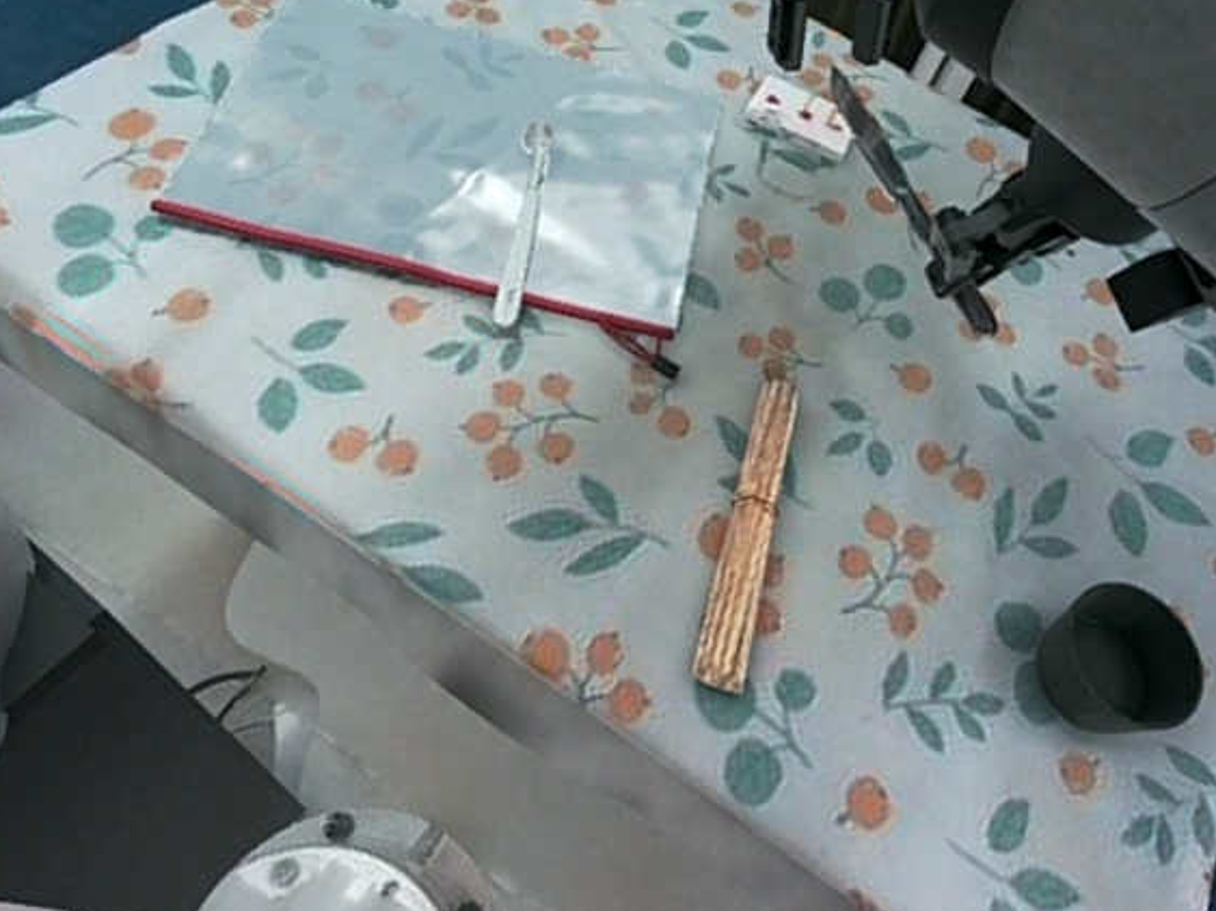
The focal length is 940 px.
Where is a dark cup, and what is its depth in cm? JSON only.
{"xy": [1091, 659], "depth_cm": 54.2}
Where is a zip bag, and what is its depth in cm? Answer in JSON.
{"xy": [294, 143], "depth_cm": 63.6}
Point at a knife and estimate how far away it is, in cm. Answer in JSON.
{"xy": [843, 93], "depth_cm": 61.8}
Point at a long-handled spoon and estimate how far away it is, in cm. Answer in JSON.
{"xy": [519, 251], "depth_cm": 61.5}
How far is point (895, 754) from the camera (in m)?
0.499
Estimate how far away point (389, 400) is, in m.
0.551
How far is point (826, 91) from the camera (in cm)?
78.4
